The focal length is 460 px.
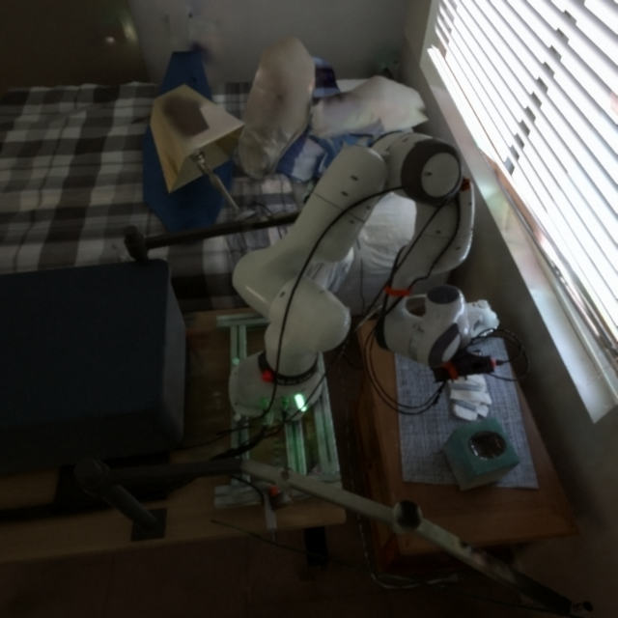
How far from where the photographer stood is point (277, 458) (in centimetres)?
107.5

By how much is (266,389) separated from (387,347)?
0.952ft

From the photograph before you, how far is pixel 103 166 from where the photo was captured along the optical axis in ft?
6.064

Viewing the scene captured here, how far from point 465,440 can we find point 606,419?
32.9cm

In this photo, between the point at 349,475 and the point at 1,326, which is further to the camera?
the point at 349,475

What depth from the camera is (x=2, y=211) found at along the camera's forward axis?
1689mm

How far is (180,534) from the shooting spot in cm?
97.4

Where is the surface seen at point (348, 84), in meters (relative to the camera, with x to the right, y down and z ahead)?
(0.193, -1.106, 2.272)

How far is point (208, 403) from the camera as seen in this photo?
115.8 centimetres

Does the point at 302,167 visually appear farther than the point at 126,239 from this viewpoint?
Yes

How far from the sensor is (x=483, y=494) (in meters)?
1.121

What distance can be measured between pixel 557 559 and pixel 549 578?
96 millimetres

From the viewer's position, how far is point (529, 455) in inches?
46.19

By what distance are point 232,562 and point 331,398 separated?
711mm

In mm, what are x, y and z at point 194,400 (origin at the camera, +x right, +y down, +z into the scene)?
(-288, 230, 1162)

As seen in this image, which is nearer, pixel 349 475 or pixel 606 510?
pixel 606 510

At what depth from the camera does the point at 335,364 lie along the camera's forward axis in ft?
6.712

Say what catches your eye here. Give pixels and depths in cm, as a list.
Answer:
- lamp (184,138): 134.9 cm
- blue white bedding (299,157): 178.6 cm
- teal tissue box (484,462): 103.9 cm
- cream pillow (267,139): 172.7 cm
